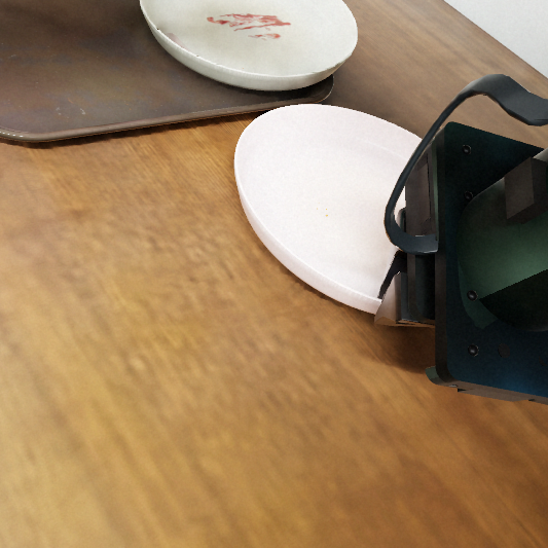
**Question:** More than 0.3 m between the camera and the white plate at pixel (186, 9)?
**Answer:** yep

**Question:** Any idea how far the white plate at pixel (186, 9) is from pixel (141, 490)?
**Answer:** approximately 0.402 m

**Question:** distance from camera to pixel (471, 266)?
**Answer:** approximately 0.189 m

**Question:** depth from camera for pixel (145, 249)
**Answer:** approximately 0.303 m

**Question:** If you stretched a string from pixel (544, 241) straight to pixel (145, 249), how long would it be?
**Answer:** approximately 0.208 m

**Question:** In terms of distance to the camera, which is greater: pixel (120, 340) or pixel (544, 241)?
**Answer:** pixel (120, 340)

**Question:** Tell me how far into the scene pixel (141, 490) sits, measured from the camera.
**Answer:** approximately 0.222 m

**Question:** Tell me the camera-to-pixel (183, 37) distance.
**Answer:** approximately 0.443 m

